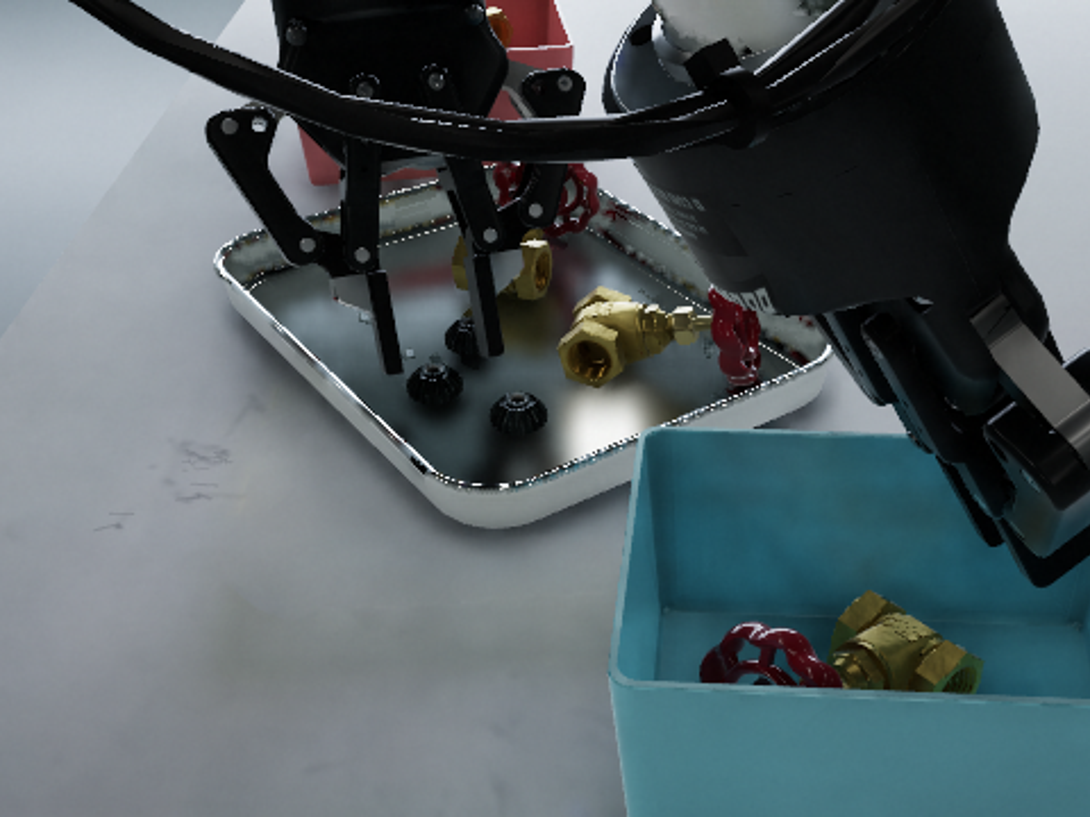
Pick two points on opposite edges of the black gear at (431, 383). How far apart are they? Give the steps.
Actual size ≈ 2.1 cm
Edges: (406, 383), (463, 383)
Apparent size = 463 − 406 = 57 px
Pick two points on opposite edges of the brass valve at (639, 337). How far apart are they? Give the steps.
Actual size ≈ 7.5 cm
Edges: (563, 337), (758, 337)
Apparent size = 758 − 563 = 195 px
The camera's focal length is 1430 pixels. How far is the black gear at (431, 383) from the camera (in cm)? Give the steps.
Distance from the camera = focal length × actual size / apparent size = 1430 × 2.1 / 57 = 52.7 cm
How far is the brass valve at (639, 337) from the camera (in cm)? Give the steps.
Distance from the camera = focal length × actual size / apparent size = 1430 × 7.5 / 195 = 55.0 cm
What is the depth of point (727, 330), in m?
0.517
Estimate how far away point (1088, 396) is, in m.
0.272
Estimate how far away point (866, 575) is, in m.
0.430
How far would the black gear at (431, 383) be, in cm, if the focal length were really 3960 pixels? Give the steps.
Distance from the camera = focal length × actual size / apparent size = 3960 × 2.1 / 57 = 145.9 cm
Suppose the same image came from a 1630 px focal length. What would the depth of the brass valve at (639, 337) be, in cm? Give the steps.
Distance from the camera = focal length × actual size / apparent size = 1630 × 7.5 / 195 = 62.7 cm
